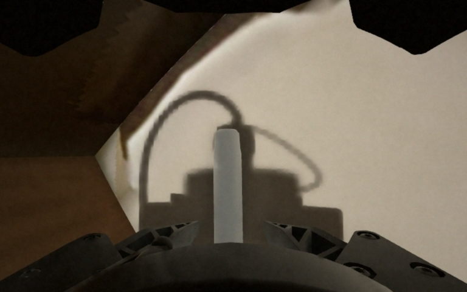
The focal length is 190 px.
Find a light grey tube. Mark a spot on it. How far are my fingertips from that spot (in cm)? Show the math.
Where the fingertips would meet: pixel (231, 224), depth: about 11.8 cm
Light grey tube: pixel (233, 233), depth: about 11.3 cm
Ahead = object depth - fingertip depth = 11.3 - 11.8 = -0.5 cm
Right of the fingertips: about 0.1 cm
Down from the fingertips: about 0.3 cm
Total distance = sqrt(ahead^2 + right^2 + down^2) = sqrt((-0.5)^2 + 0.1^2 + 0.3^2) = 0.6 cm
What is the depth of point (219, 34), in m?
0.152
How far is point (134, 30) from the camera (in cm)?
10.9
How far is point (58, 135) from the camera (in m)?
0.118
